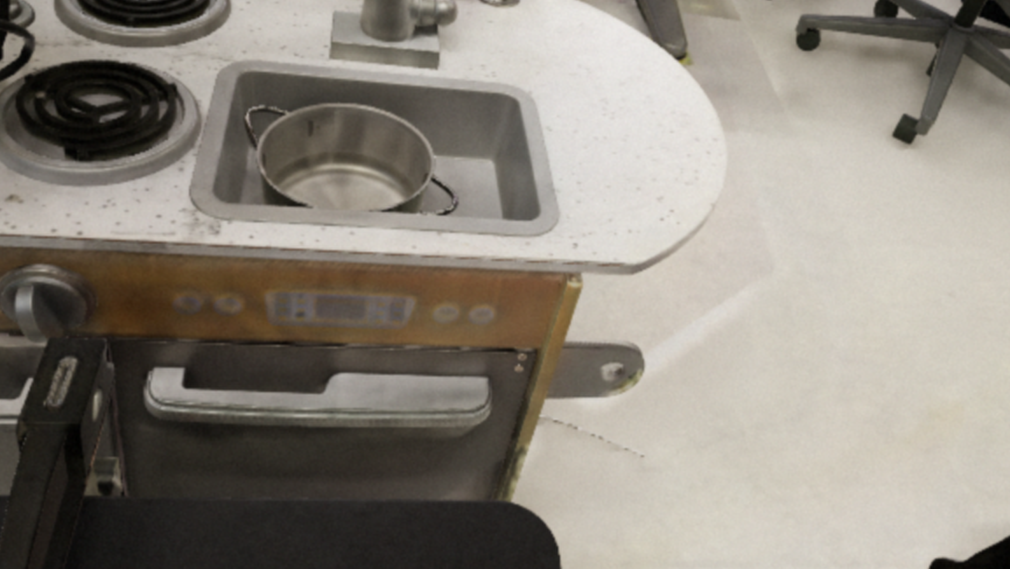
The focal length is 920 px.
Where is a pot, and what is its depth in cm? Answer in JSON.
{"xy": [389, 163], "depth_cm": 75.3}
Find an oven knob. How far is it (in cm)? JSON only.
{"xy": [65, 309], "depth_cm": 58.6}
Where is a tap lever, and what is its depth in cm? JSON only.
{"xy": [441, 9], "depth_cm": 77.3}
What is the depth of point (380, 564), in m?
0.30
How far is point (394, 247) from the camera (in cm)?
61.1
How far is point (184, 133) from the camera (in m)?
0.64
